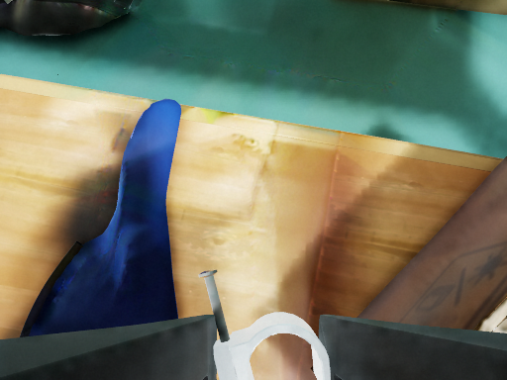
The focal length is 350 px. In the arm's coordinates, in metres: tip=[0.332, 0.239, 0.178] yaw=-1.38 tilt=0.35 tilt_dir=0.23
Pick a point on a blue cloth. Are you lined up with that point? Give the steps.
Blue cloth: pixel (125, 279)
Where the gripper would land: (262, 309)
Error right in the picture ≈ -0.084 m
Error up in the picture ≈ 0.018 m
Picture right, in the arm's axes = (cos(yaw), sin(yaw)) = (cos(-1.38), sin(-1.38)) = (0.190, -0.982)
Picture up, in the arm's axes = (-sin(yaw), cos(yaw)) = (0.982, 0.190)
Move = error right · picture right + error up · picture up = -0.084 · (0.190, -0.982) + 0.018 · (0.982, 0.190) = (0.002, 0.086) m
Target = tip + move = (0.332, 0.239) + (0.002, 0.086) = (0.334, 0.325) m
Distance to move = √(0.002² + 0.086²) = 0.086 m
Lined up (within 0.02 m)? 0.086 ≥ 0.02, so no
